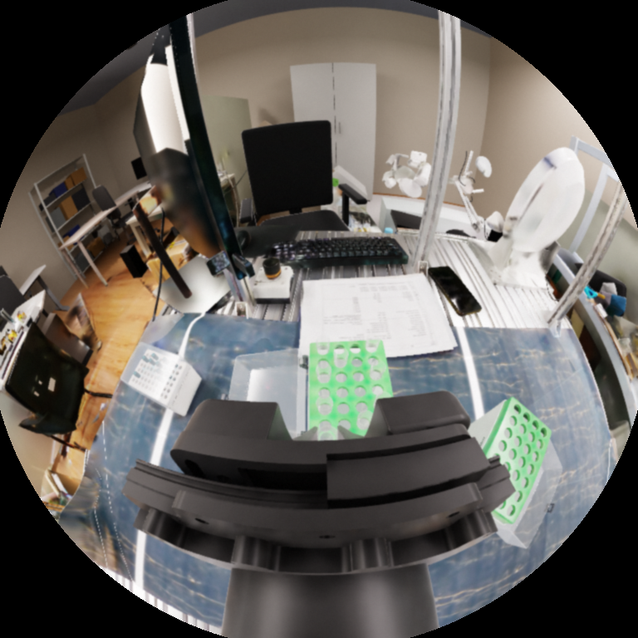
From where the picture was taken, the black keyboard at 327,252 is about 550 millimeters away.
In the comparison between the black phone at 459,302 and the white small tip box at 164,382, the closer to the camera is the white small tip box.
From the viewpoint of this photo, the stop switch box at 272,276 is 446 millimeters away.
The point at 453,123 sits 256 millimeters from the camera.
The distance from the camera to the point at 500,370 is 344 millimeters.
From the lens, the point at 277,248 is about 605 millimeters away.
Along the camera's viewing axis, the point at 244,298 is 439 millimeters out.
